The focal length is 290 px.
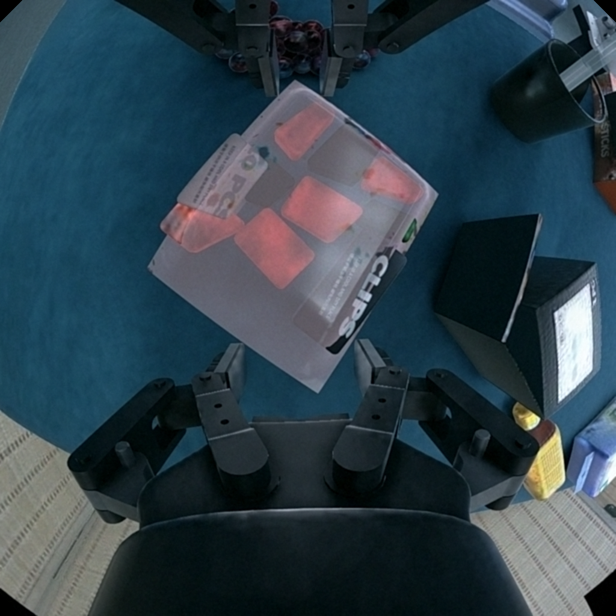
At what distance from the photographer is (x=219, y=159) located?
4.91 inches

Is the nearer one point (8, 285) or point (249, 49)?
point (249, 49)

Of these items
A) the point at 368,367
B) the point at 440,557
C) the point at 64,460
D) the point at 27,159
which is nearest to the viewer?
the point at 440,557

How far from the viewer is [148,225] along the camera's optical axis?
0.211 meters

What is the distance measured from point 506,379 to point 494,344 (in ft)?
0.184

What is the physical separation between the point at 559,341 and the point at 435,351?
116 mm

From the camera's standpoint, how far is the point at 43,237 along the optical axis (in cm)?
20.2

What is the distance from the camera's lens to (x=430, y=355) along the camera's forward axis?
248 mm

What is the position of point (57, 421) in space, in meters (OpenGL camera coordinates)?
(-0.306, -0.139, -0.240)

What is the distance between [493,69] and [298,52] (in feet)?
0.731

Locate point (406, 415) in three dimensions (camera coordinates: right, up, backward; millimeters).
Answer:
(40, -44, -108)

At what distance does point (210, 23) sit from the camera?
0.074 metres

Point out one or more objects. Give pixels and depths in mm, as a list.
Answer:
- translucent pack (293, 200): 126 mm
- black box (483, 308): 171 mm
- black cup (541, 91): 138 mm

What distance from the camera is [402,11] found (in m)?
0.074

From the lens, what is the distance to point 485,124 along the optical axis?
209mm

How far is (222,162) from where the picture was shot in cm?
12.5

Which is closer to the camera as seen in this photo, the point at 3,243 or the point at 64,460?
the point at 3,243

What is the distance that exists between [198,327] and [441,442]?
0.657 ft
